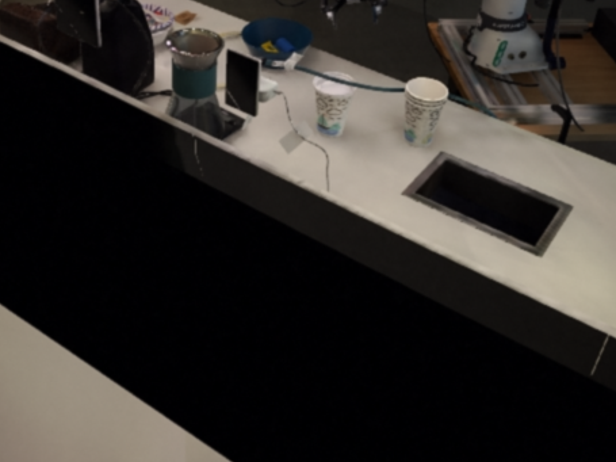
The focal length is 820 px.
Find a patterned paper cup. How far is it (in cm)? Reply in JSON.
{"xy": [329, 118], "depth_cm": 174.5}
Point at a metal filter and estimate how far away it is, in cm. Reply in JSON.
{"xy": [201, 42], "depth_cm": 164.1}
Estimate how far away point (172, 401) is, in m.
2.113
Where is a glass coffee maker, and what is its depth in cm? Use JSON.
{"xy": [198, 107], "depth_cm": 163.4}
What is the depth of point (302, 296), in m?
1.621
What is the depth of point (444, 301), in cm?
139.8
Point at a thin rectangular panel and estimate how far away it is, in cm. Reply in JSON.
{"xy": [73, 25], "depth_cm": 164.1}
